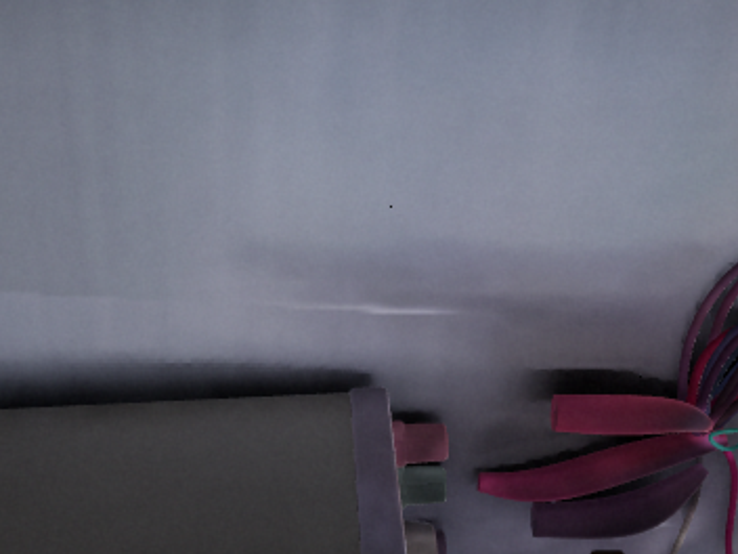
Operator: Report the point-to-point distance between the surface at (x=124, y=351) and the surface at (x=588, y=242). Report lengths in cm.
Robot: 14.0
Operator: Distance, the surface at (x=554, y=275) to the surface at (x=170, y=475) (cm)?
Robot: 12.4
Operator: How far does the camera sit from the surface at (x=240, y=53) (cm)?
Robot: 29.2
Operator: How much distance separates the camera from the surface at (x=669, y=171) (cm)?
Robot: 31.6
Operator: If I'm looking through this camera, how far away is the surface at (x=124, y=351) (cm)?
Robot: 33.6
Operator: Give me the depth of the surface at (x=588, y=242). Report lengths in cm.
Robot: 32.6
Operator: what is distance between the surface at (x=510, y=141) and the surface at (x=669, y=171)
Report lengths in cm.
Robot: 4.6
